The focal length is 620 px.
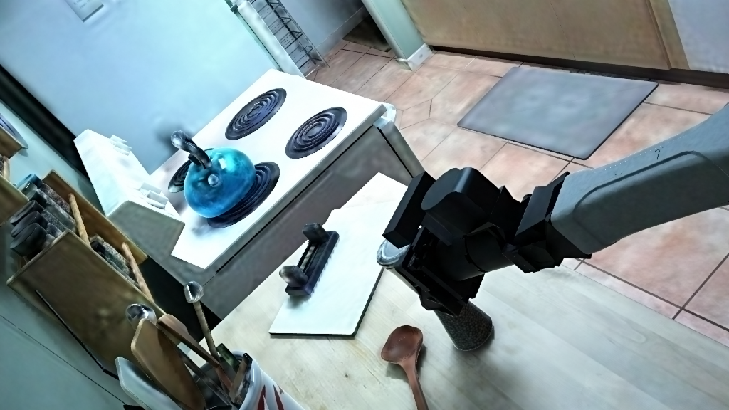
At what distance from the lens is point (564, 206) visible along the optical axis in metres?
0.560

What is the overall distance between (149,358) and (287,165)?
844 millimetres

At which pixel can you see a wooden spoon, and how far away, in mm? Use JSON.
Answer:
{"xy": [398, 351], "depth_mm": 911}

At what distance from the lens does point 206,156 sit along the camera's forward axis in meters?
1.439

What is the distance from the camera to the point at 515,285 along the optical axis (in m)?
0.893

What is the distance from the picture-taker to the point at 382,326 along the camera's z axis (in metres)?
0.980

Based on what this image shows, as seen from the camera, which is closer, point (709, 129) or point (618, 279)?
point (709, 129)

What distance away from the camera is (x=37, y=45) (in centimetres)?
184.4

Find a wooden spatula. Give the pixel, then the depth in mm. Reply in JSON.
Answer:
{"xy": [167, 361], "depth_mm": 781}

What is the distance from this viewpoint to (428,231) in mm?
743

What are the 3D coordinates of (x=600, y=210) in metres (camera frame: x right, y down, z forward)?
(0.203, 0.005, 0.534)

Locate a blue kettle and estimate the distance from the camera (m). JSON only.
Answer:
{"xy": [212, 196], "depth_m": 1.485}

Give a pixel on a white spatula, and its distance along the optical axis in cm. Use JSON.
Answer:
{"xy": [148, 392], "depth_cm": 72.2}

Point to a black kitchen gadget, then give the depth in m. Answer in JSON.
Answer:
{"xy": [311, 261], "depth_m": 1.156}

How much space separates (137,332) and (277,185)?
77.9cm

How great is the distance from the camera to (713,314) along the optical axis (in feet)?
5.526

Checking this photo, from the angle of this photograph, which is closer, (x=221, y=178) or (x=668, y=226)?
(x=221, y=178)

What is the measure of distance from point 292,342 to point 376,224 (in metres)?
0.266

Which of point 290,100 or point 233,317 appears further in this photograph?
point 290,100

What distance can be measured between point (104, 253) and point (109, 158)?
67.2 cm

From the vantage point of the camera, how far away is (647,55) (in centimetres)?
235.7

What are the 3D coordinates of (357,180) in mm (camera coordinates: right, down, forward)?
(-18, -61, 1533)
